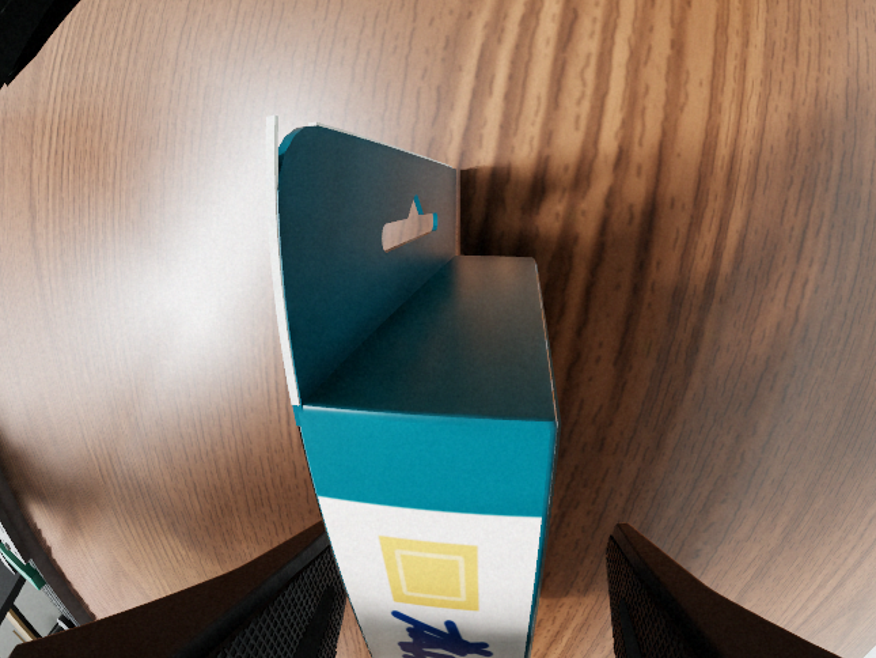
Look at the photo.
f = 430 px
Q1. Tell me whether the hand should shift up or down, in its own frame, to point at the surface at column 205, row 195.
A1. up

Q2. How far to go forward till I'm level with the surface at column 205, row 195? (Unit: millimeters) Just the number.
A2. 39

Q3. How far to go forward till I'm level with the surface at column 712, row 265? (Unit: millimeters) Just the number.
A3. 35

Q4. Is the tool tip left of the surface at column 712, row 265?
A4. yes

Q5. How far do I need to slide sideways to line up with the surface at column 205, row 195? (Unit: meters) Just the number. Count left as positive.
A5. 0.083

